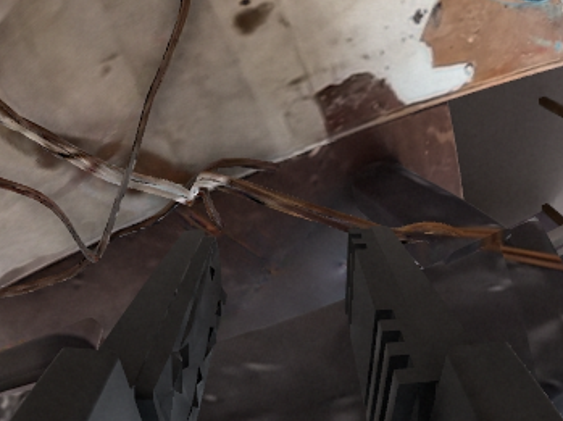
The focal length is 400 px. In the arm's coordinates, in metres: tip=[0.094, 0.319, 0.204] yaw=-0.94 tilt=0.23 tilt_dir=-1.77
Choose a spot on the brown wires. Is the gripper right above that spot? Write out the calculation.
Brown wires: at (247, 189)
Spot straight below the gripper: (244, 101)
Gap right in the image: about -0.002 m
Gap up in the image: about -0.027 m
Image right, in the arm's axes = (cos(yaw), sin(yaw)) = (cos(-0.94), sin(-0.94)) = (0.590, -0.808)
Image up, in the arm's axes = (-sin(yaw), cos(yaw)) = (0.808, 0.590)
Move = gap right * image right + gap up * image up = -0.002 * (0.590, -0.808) + (-0.027) * (0.808, 0.590) = (-0.023, -0.014) m
Goal = tip + move = (0.094, 0.319) + (-0.023, -0.014) = (0.071, 0.305) m
Distance to move = sqrt((-0.023)^2 + (-0.014)^2) = 0.027 m
Lined up (within 0.02 m)? 0.027 >= 0.02, so no
